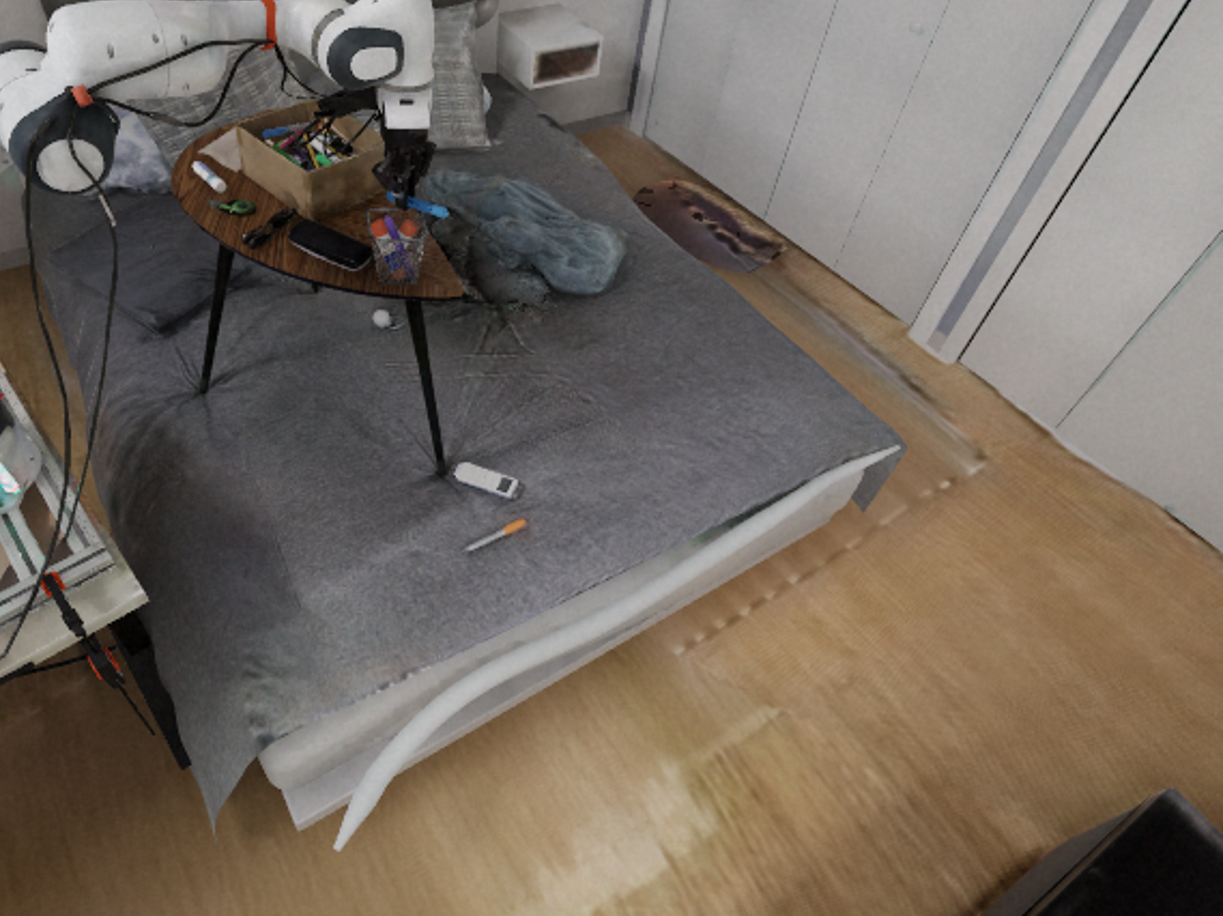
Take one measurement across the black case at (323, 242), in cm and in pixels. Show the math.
Physical size ≈ 15.5 cm
Endpoints: (292, 228), (367, 262)
Size in the image = √((367 − 292)² + (262 − 228)²) = 82 px
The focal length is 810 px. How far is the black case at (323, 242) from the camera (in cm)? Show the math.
Distance = focal length × physical size ÷ size in the image = 810 × 15.5 ÷ 82 = 153.1 cm
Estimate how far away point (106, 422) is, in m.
1.872
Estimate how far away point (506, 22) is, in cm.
297.2
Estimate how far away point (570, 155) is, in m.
2.667
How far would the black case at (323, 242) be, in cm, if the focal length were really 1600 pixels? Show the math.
Distance = focal length × physical size ÷ size in the image = 1600 × 15.5 ÷ 82 = 302.4 cm
